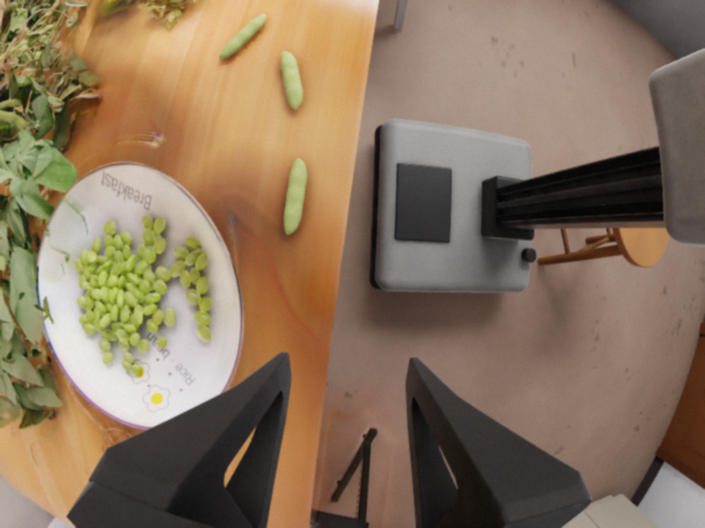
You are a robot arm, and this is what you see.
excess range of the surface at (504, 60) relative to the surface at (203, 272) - 743 millimetres.
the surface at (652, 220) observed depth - 281 millimetres.
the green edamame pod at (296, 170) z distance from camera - 210 millimetres.
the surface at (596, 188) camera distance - 375 millimetres.
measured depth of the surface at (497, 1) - 925 millimetres.
